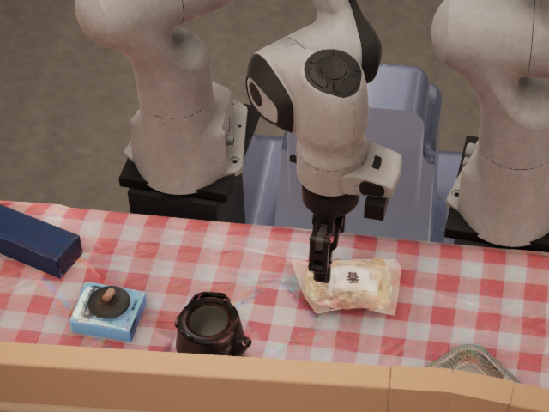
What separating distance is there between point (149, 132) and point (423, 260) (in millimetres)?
442

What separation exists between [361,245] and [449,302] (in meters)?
0.163

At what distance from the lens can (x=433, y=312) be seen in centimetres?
202.8

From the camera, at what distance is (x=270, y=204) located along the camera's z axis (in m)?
2.684

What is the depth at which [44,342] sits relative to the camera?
2016 millimetres

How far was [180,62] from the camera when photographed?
80.13 inches

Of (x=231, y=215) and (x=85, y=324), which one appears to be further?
(x=231, y=215)

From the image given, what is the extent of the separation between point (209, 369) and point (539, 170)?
1.335 metres

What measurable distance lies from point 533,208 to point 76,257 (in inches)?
26.00

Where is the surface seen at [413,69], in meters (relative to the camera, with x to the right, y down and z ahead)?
(0.223, -0.219, 2.346)

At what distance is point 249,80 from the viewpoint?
181.4 centimetres

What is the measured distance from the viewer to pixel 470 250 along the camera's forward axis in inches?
82.97

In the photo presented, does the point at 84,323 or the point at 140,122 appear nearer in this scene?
the point at 84,323

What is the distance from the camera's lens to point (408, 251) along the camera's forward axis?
6.924ft

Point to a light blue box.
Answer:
(89,323)

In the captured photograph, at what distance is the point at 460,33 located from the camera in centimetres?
187.0

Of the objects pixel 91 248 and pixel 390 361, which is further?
pixel 91 248

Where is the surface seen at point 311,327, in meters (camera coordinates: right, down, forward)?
(0.052, 0.168, 2.017)

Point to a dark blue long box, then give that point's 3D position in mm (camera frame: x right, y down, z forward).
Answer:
(20,254), at (-368, 70, 2109)
